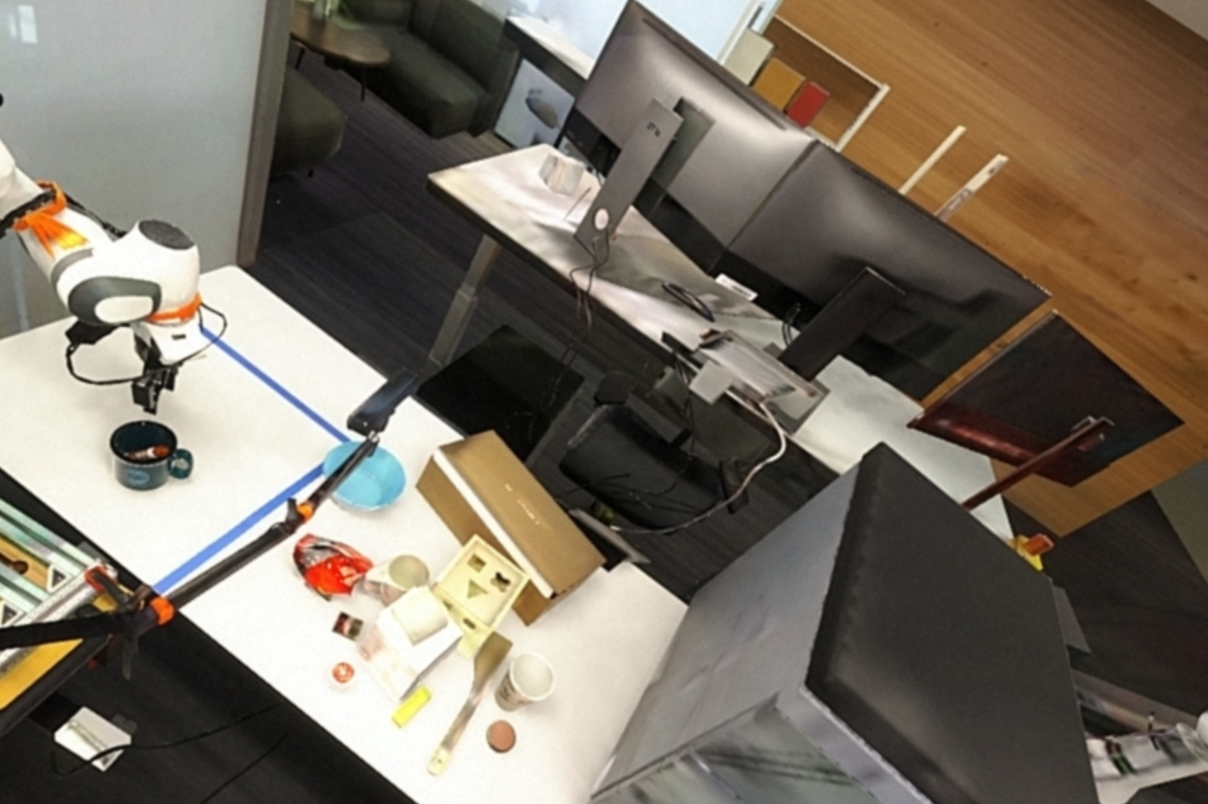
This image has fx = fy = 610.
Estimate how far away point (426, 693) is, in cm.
110.6
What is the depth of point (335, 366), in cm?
156.3
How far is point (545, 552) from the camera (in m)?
1.28
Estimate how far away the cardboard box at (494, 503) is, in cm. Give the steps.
Actual size ≈ 42.2 cm
Opposite edges: (447, 444), (567, 595)
Apparent size = √((567 - 447)² + (595 - 444)²) = 193 px
Depth = focal length × actual size / apparent size = 610 × 42.2 / 193 = 133.4 cm
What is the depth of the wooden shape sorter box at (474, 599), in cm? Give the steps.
Actual size ≈ 14.0 cm
Opposite edges: (441, 573), (500, 619)
Apparent size = √((500 - 441)² + (619 - 573)²) = 75 px
Depth = focal length × actual size / apparent size = 610 × 14.0 / 75 = 113.9 cm
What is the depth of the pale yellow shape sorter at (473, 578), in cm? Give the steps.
Actual size ≈ 12.0 cm
Opposite edges: (456, 565), (505, 604)
Apparent size = √((505 - 456)² + (604 - 565)²) = 63 px
Depth = focal length × actual size / apparent size = 610 × 12.0 / 63 = 116.2 cm
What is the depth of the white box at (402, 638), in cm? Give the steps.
Actual size ≈ 13.5 cm
Opposite edges: (379, 614), (433, 671)
Apparent size = √((433 - 379)² + (671 - 614)²) = 79 px
Depth = focal length × actual size / apparent size = 610 × 13.5 / 79 = 104.2 cm
